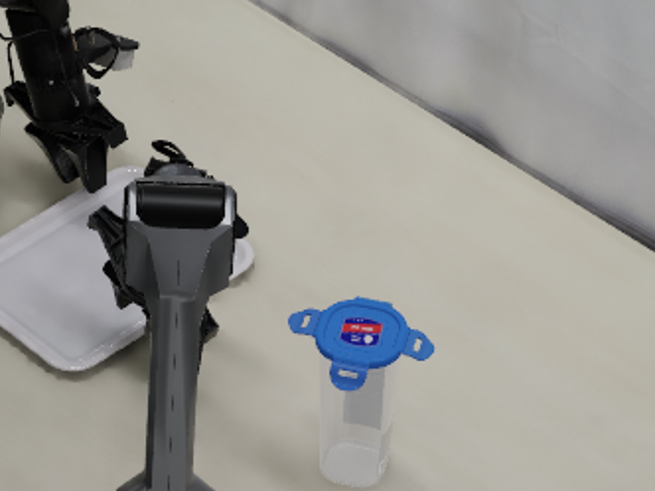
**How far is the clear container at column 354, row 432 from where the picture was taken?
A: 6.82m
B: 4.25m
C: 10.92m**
B

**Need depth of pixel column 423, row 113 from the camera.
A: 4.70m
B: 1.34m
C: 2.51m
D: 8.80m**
A

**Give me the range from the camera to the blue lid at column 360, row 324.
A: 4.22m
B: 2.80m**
A

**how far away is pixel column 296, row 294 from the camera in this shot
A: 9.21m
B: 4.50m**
B

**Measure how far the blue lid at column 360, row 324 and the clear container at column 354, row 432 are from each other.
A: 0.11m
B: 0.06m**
A

